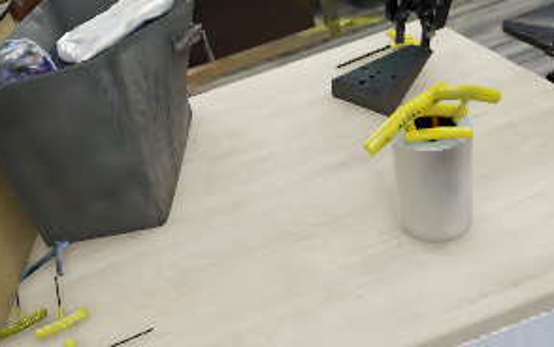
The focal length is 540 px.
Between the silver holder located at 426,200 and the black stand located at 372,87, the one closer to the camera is the silver holder.
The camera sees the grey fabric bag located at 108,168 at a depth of 835 millimeters.
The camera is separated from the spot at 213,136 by 1105 millimeters.
